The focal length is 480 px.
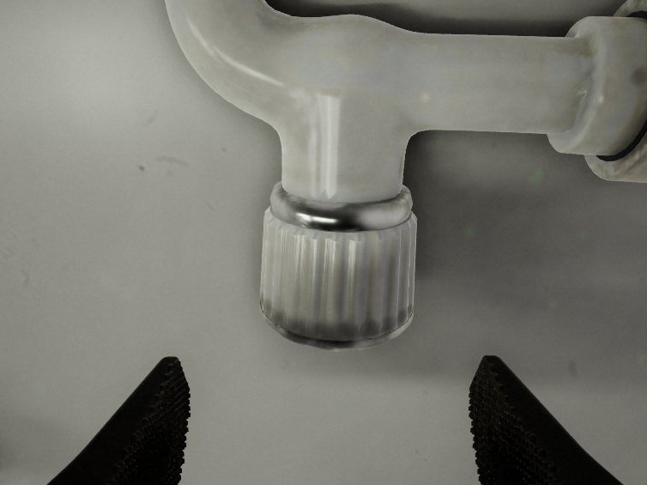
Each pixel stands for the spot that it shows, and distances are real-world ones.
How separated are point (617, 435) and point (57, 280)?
201mm

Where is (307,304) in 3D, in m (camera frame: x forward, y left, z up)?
(0.104, 0.003, -0.014)

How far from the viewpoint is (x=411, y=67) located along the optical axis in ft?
0.306

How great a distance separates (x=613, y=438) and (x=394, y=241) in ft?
0.451

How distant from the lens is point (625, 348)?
156 millimetres

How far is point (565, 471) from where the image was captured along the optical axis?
0.073 meters

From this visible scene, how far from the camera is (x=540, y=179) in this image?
0.426ft

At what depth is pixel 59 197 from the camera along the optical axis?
134 mm

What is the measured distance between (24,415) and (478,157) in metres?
0.180

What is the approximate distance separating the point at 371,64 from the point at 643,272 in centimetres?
10.9

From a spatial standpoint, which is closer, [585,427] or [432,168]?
[432,168]

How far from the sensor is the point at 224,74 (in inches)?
3.80

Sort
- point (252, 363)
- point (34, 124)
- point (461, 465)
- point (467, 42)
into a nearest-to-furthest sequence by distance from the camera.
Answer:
point (467, 42) → point (34, 124) → point (252, 363) → point (461, 465)

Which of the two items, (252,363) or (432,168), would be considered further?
(252,363)

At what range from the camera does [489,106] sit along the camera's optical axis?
0.095 metres

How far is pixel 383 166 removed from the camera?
0.100 m

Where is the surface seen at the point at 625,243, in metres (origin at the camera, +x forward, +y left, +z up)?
(0.138, -0.088, 0.000)

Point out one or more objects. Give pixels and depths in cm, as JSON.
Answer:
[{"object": "white plastic water faucet", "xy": [335, 227], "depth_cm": 9.9}]
